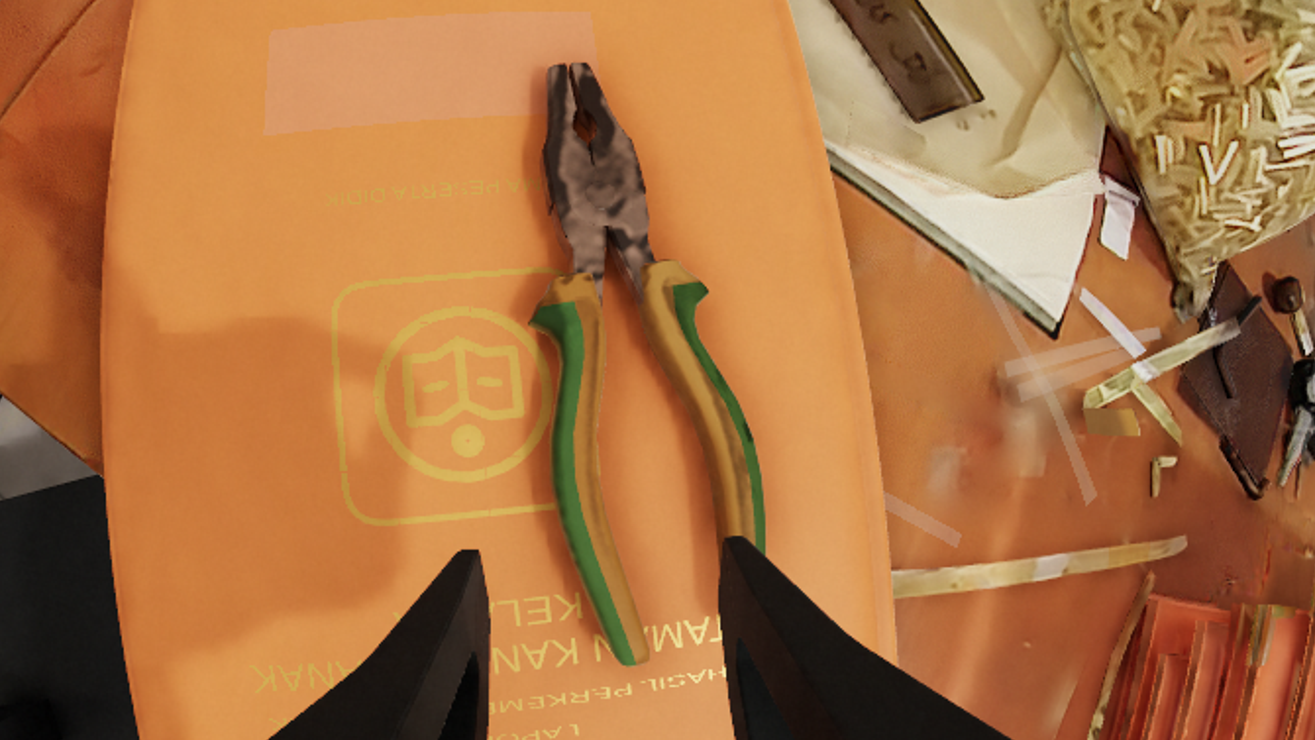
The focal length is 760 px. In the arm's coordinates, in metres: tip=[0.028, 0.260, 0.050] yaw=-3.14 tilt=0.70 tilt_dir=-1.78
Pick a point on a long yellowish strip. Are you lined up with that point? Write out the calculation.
Long yellowish strip: at (1125, 554)
Spot straight below the gripper: (533, 539)
Error right in the picture ≈ 0.250 m
Error up in the picture ≈ -0.032 m
Picture right, in the arm's axes = (cos(yaw), sin(yaw)) = (cos(-3.14), sin(-3.14)) = (-1.000, -0.002)
Picture up, in the arm's axes = (-sin(yaw), cos(yaw)) = (0.002, -1.000)
Move = error right × picture right + error up × picture up = 0.250 × (-1.000, -0.002) + (-0.032) × (0.002, -1.000) = (-0.250, 0.032) m
Goal = tip + move = (0.028, 0.260) + (-0.250, 0.032) = (-0.222, 0.292) m
Length of the move = √((-0.250)² + 0.032²) = 0.252 m
Lined up (within 0.02 m)? 0.252 ≥ 0.02, so no
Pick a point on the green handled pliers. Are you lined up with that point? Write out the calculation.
Green handled pliers: at (613, 187)
Spot straight below the gripper: (533, 539)
Error right in the picture ≈ 0.024 m
Error up in the picture ≈ 0.098 m
Picture right, in the arm's axes = (cos(yaw), sin(yaw)) = (cos(-3.14), sin(-3.14)) = (-1.000, -0.002)
Picture up, in the arm's axes = (-sin(yaw), cos(yaw)) = (0.002, -1.000)
Move = error right × picture right + error up × picture up = 0.024 × (-1.000, -0.002) + 0.098 × (0.002, -1.000) = (-0.024, -0.098) m
Goal = tip + move = (0.028, 0.260) + (-0.024, -0.098) = (0.004, 0.162) m
Length of the move = √((-0.024)² + (-0.098)²) = 0.101 m
Lined up (within 0.02 m)? 0.101 ≥ 0.02, so no
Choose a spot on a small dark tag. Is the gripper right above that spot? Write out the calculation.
Small dark tag: at (876, 28)
Spot straight below the gripper: (533, 539)
Error right in the picture ≈ 0.145 m
Error up in the picture ≈ 0.190 m
Picture right, in the arm's axes = (cos(yaw), sin(yaw)) = (cos(-3.14), sin(-3.14)) = (-1.000, -0.002)
Picture up, in the arm's axes = (-sin(yaw), cos(yaw)) = (0.002, -1.000)
Move = error right × picture right + error up × picture up = 0.145 × (-1.000, -0.002) + 0.190 × (0.002, -1.000) = (-0.145, -0.190) m
Goal = tip + move = (0.028, 0.260) + (-0.145, -0.190) = (-0.117, 0.070) m
Length of the move = √((-0.145)² + (-0.190)²) = 0.239 m
Lined up (within 0.02 m)? 0.239 ≥ 0.02, so no
